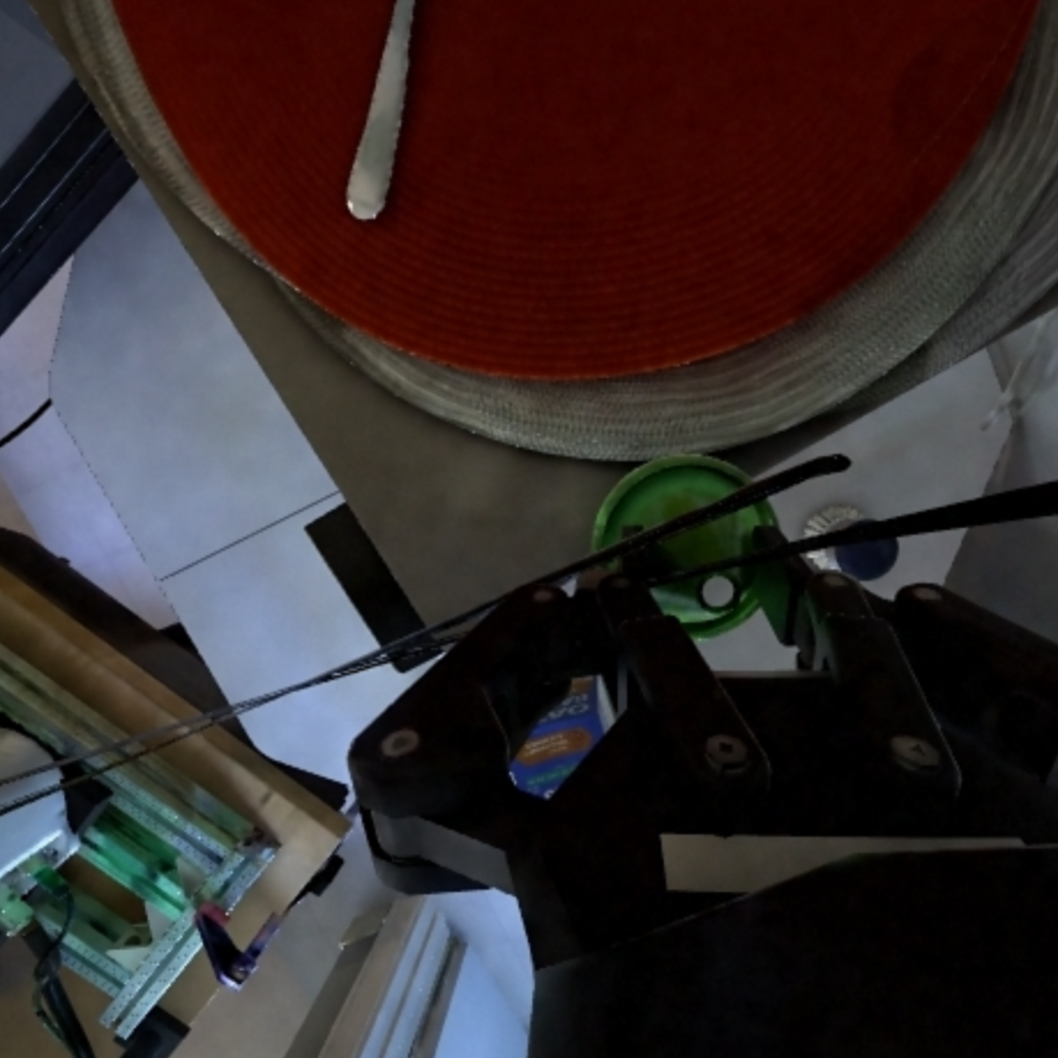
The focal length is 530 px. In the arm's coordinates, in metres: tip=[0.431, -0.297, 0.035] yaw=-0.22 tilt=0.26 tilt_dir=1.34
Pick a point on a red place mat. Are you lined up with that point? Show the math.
Red place mat: at (920, 118)
Going straight down, the gripper lands at: (667, 522)
Offset right in the image ≈ 0.096 m
Offset up in the image ≈ 0.162 m
Image right, in the arm's axes = (cos(yaw), sin(yaw)) = (cos(-0.22), sin(-0.22)) = (0.976, -0.218)
Image up, in the arm's axes = (-sin(yaw), cos(yaw)) = (0.218, 0.976)
Move = offset right × image right + offset up × image up = 0.096 × (0.976, -0.218) + 0.162 × (0.218, 0.976) = (0.129, 0.137) m
Goal = tip + move = (0.431, -0.297) + (0.129, 0.137) = (0.560, -0.160) m
Length of the move = √(0.129² + 0.137²) = 0.188 m
Lined up (within 0.02 m)? 0.188 ≥ 0.02, so no
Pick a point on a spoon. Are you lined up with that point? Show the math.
Spoon: at (383, 153)
Going straight down, the gripper lands at: (667, 522)
Offset right in the image ≈ -0.116 m
Offset up in the image ≈ 0.154 m
Image right, in the arm's axes = (cos(yaw), sin(yaw)) = (cos(-0.22), sin(-0.22)) = (0.976, -0.218)
Image up, in the arm's axes = (-sin(yaw), cos(yaw)) = (0.218, 0.976)
Move = offset right × image right + offset up × image up = -0.116 × (0.976, -0.218) + 0.154 × (0.218, 0.976) = (-0.080, 0.176) m
Goal = tip + move = (0.431, -0.297) + (-0.080, 0.176) = (0.351, -0.121) m
Length of the move = √((-0.080)² + 0.176²) = 0.193 m
Lined up (within 0.02 m)? 0.193 ≥ 0.02, so no
